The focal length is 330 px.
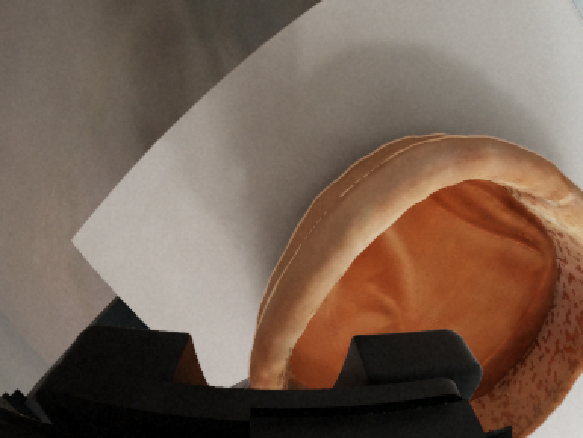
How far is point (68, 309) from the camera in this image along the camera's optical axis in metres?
1.121

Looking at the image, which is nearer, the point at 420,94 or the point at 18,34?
the point at 420,94

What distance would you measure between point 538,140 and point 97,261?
0.313 m

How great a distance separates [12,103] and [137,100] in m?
0.587

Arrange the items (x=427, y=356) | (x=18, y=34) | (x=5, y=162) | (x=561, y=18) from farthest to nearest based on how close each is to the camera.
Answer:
(x=5, y=162), (x=18, y=34), (x=561, y=18), (x=427, y=356)

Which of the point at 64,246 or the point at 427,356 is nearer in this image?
the point at 427,356

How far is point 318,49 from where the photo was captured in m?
0.161

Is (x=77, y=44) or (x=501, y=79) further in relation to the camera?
(x=77, y=44)

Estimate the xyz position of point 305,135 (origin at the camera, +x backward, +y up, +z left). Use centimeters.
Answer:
(-17.5, 4.5, -0.8)

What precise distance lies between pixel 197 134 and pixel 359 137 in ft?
0.297

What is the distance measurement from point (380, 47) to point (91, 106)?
104.2 centimetres

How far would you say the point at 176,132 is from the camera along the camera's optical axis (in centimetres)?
17.6

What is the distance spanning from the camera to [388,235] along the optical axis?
0.170 meters

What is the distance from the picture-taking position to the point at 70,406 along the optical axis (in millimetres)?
31

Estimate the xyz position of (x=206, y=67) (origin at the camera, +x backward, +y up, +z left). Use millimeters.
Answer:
(-854, 440, 237)

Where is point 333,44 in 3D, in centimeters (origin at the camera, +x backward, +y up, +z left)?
(-16.0, 9.4, -2.4)

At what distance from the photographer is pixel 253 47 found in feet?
2.744

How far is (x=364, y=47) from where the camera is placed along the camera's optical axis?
0.159m

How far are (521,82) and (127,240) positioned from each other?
0.275 meters

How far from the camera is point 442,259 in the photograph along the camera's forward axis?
18.1 centimetres

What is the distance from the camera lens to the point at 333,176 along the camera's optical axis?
0.181m

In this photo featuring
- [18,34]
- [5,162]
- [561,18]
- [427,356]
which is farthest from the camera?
[5,162]

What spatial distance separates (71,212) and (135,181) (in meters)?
1.064
